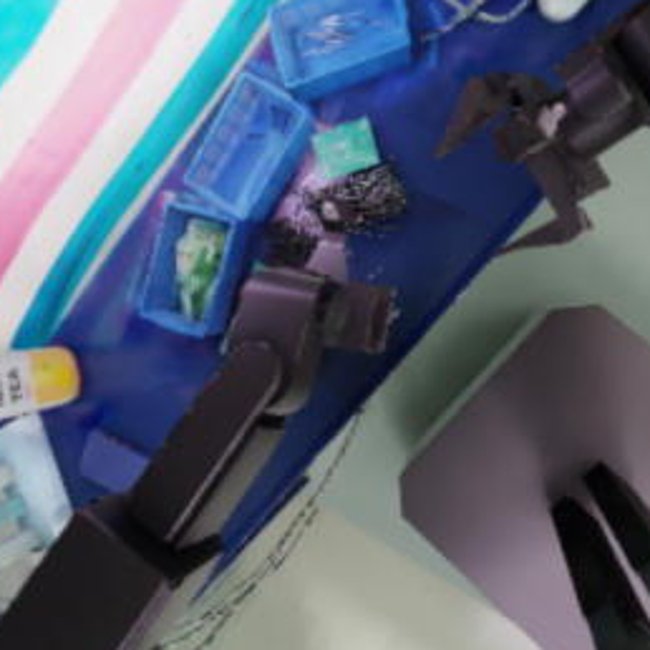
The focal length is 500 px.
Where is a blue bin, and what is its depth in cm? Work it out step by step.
Location: (379, 59)
Endpoints: (274, 60), (405, 8)
Span in the image = √((405 - 274)² + (60 - 8)²) = 141 px
Real span ≈ 14.8 cm
Distance from the camera = focal length · real span / span in the image = 500 · 14.8 / 141 = 52.5 cm
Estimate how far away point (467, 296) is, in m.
1.281
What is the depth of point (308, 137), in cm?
57.9
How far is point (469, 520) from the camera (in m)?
1.053
